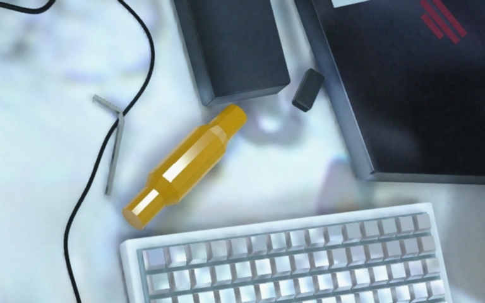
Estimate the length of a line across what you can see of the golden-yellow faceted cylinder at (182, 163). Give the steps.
Real size ≈ 3.6 cm
Edges: (170, 151), (199, 180)
Apparent size = √((199 − 170)² + (180 − 151)²) = 41 px
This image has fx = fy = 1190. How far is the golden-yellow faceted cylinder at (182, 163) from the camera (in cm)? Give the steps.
Depth = focal length × real size ÷ apparent size = 1190 × 3.6 ÷ 41 = 104.5 cm
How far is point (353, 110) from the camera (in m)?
1.109
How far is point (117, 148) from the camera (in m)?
1.031
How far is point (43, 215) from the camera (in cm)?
99.3
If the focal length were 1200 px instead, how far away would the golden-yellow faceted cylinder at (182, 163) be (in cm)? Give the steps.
Depth = focal length × real size ÷ apparent size = 1200 × 3.6 ÷ 41 = 105.4 cm
